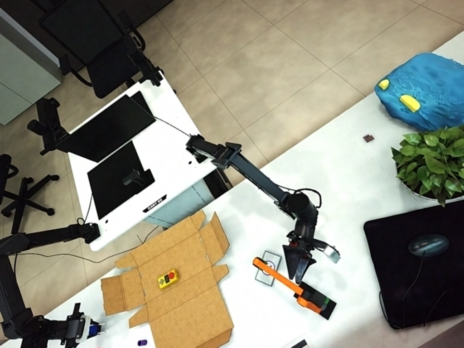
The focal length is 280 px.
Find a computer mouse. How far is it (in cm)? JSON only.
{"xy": [437, 242], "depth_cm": 75.0}
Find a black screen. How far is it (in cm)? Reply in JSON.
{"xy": [93, 135], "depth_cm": 126.8}
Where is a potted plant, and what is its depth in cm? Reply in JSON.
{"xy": [442, 174], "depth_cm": 69.2}
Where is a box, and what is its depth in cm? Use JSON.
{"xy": [195, 312], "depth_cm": 94.4}
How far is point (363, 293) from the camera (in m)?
0.81
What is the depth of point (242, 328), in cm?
88.1
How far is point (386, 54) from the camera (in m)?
2.01
